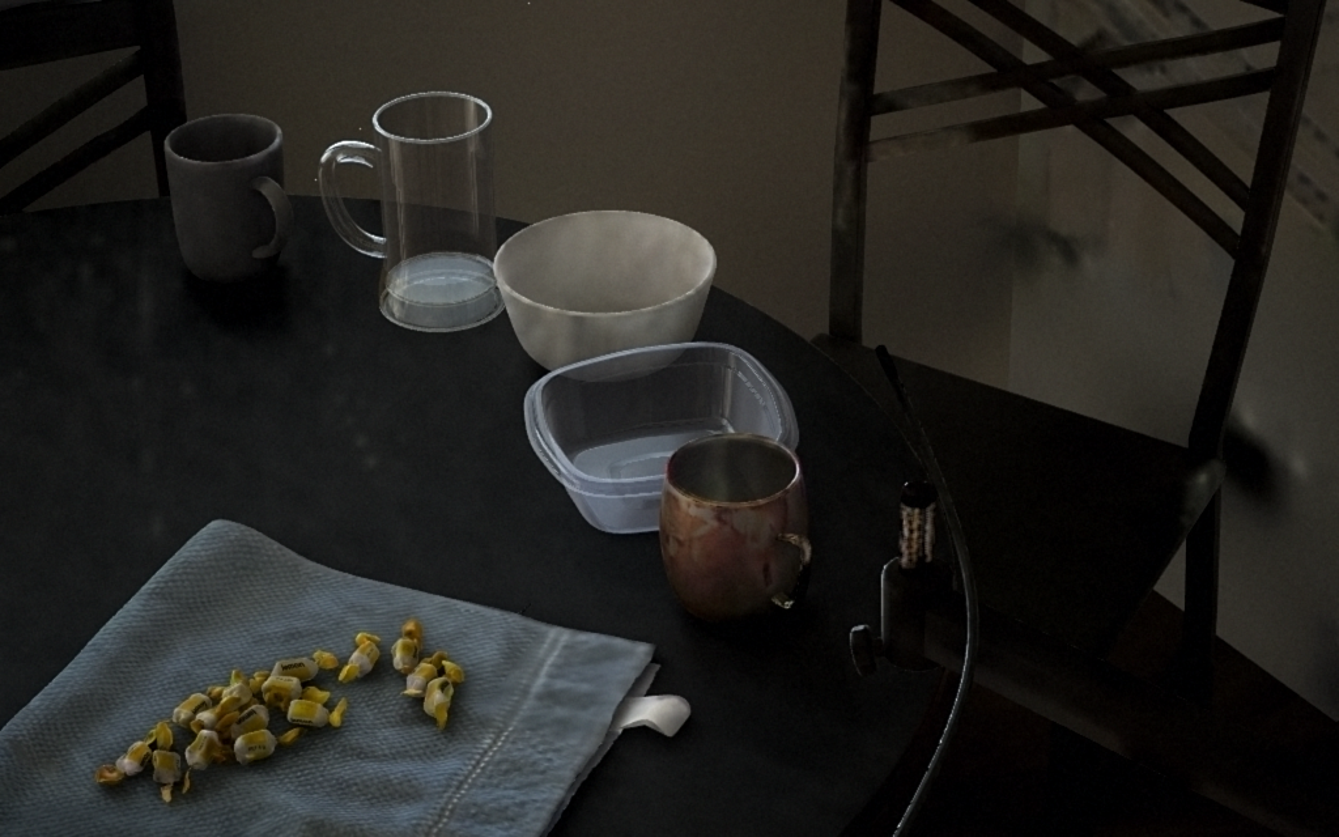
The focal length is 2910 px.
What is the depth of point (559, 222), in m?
2.138
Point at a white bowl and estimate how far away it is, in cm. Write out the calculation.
Position in the image: (602, 283)
Edge pixels: (504, 304), (716, 259)
Apparent size = sqrt((716 - 504)^2 + (304 - 259)^2) = 217 px
Actual size ≈ 15.7 cm
Distance = focal length * actual size / apparent size = 2910 * 15.7 / 217 = 210.5 cm
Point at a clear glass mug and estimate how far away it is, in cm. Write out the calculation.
Position in the image: (428, 275)
Edge pixels: (402, 97), (416, 329)
Apparent size = sqrt((416 - 402)^2 + (329 - 97)^2) = 232 px
Actual size ≈ 17.1 cm
Distance = focal length * actual size / apparent size = 2910 * 17.1 / 232 = 214.5 cm
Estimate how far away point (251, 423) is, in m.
2.041
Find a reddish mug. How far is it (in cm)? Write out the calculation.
Position in the image: (730, 573)
Edge pixels: (726, 433), (742, 624)
Apparent size = sqrt((742 - 726)^2 + (624 - 433)^2) = 192 px
Actual size ≈ 12.2 cm
Distance = focal length * actual size / apparent size = 2910 * 12.2 / 192 = 184.9 cm
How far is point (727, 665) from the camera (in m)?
1.789
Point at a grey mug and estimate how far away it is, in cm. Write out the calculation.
Position in the image: (226, 200)
Edge pixels: (219, 115), (241, 282)
Apparent size = sqrt((241 - 219)^2 + (282 - 115)^2) = 168 px
Actual size ≈ 13.1 cm
Distance = focal length * actual size / apparent size = 2910 * 13.1 / 168 = 226.9 cm
